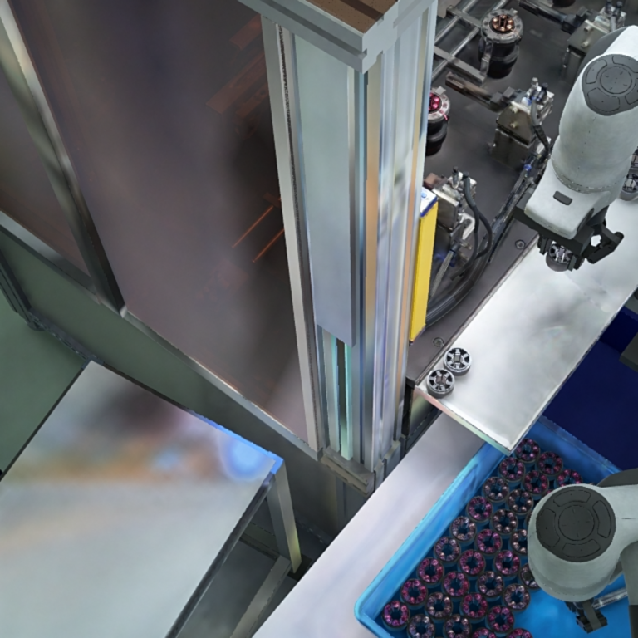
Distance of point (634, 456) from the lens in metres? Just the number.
2.23

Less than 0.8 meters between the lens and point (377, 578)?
no

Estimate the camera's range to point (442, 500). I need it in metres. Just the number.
1.42

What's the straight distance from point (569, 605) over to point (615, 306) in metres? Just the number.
0.44

